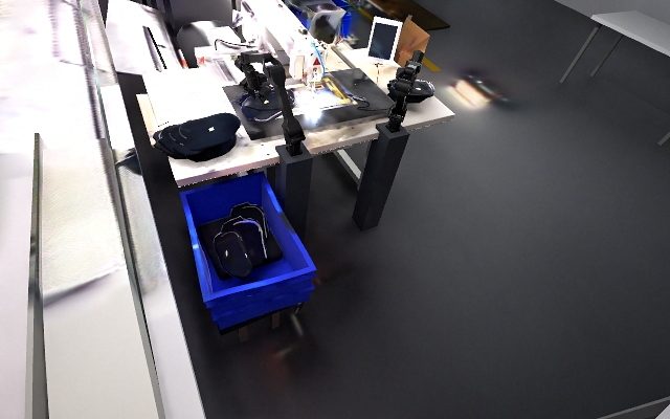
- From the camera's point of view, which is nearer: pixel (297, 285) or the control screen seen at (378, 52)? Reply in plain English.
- That's pixel (297, 285).
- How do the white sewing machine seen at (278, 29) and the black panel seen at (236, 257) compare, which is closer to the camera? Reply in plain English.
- The black panel is nearer.
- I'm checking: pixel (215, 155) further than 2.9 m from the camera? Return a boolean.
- false
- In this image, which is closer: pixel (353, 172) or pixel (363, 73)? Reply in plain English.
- pixel (363, 73)
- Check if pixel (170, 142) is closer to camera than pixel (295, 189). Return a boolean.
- true
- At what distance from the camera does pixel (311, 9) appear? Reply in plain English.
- Estimated at 2.58 m.
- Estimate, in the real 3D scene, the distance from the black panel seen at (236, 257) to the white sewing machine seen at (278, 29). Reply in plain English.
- roughly 1.32 m
